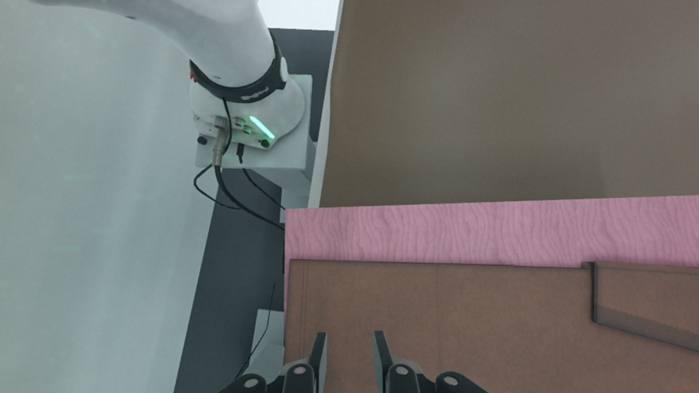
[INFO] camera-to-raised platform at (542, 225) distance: 22.4 centimetres
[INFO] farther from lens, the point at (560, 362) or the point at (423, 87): The point at (423, 87)
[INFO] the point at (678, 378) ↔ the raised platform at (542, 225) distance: 16.1 centimetres
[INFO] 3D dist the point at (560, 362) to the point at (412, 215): 17.9 centimetres
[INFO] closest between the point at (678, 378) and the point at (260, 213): The point at (678, 378)
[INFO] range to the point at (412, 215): 22.9 centimetres
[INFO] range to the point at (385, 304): 21.2 centimetres
